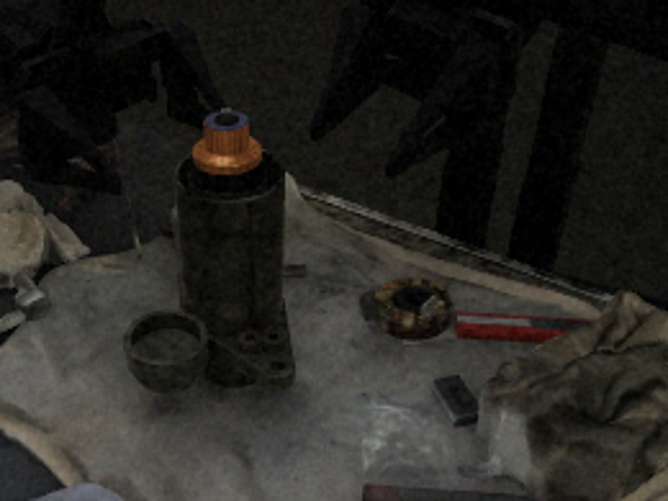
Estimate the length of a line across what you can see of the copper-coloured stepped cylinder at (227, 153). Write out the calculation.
True span ≈ 4.9 cm
Edges: (227, 108), (227, 200)
Span in pixels = 200 − 108 = 92 px
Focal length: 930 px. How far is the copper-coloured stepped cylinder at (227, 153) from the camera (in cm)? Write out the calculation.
Depth = focal length × true span ÷ span in pixels = 930 × 4.9 ÷ 92 = 49.5 cm
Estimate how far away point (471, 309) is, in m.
0.650
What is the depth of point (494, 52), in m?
0.515
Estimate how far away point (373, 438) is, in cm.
56.0
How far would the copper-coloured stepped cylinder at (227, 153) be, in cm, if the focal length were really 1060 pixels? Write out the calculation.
Depth = focal length × true span ÷ span in pixels = 1060 × 4.9 ÷ 92 = 56.5 cm
